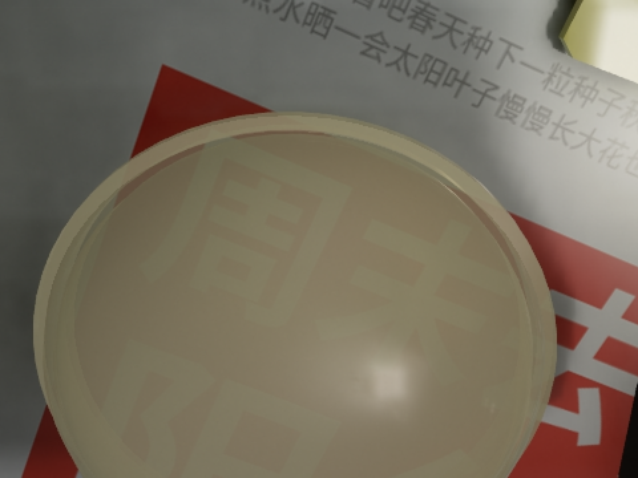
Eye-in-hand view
the surface at (21,434) depth from viewpoint ... 9.2 centimeters
the surface at (525,231) depth from viewpoint ... 7.9 centimeters
the surface at (77,112) depth from viewpoint ... 7.4 centimeters
the surface at (568,8) depth from viewpoint ... 6.9 centimeters
